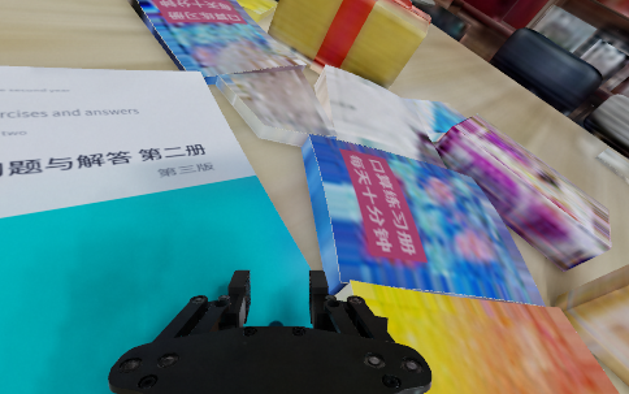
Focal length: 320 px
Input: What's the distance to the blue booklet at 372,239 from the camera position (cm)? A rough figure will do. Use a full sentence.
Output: The blue booklet at 372,239 is at a depth of 25 centimetres.
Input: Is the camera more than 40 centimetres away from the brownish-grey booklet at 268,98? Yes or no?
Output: no
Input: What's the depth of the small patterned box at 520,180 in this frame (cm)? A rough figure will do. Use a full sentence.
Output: The z-distance from the camera to the small patterned box at 520,180 is 39 centimetres.
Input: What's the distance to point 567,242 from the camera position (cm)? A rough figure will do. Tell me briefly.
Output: The camera's distance to point 567,242 comes out to 39 centimetres.
